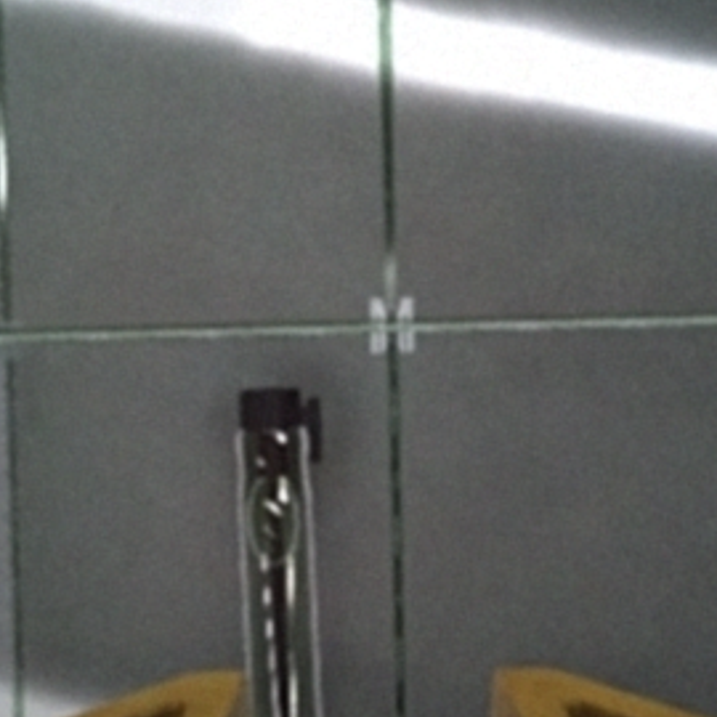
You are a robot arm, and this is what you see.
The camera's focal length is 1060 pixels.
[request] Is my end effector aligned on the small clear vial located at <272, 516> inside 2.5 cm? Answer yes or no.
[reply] yes
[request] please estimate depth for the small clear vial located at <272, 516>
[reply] Estimated at 11.8 cm.
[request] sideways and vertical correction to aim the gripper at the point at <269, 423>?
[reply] 1.0 cm left and 1.3 cm up, roughly.
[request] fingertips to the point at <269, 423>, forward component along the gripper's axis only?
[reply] That'd be 3.0 cm.
